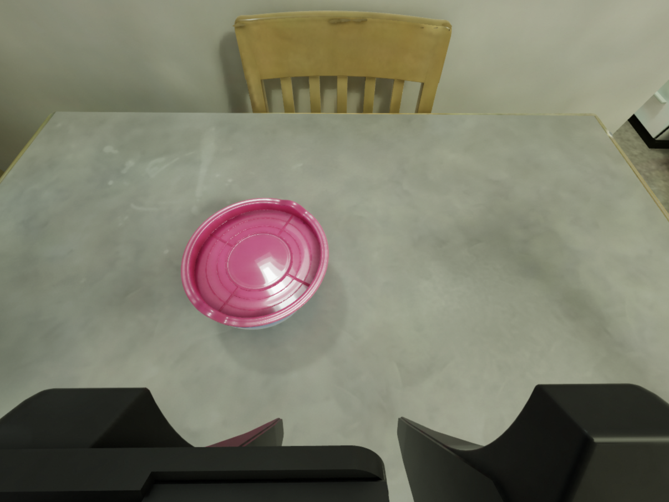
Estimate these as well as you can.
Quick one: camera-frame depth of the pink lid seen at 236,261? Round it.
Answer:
35 centimetres
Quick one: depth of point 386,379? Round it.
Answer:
35 centimetres
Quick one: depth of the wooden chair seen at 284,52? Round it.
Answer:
57 centimetres
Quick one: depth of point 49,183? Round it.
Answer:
51 centimetres
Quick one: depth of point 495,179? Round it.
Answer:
51 centimetres
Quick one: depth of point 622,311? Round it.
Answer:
38 centimetres
